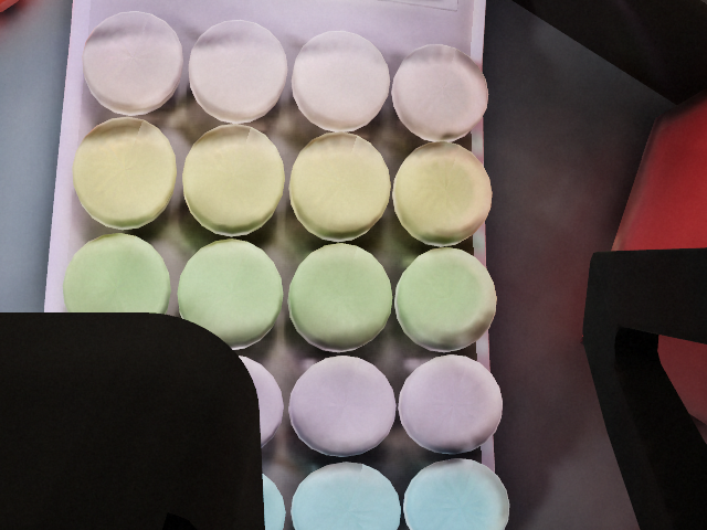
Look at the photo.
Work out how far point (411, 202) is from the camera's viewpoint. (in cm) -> 16.0 cm
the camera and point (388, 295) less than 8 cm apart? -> no
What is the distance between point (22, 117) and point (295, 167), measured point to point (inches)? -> 2.4 in
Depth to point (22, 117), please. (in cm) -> 17.5 cm
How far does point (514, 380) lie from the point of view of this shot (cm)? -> 18.3 cm
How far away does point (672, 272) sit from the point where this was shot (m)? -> 0.093 m
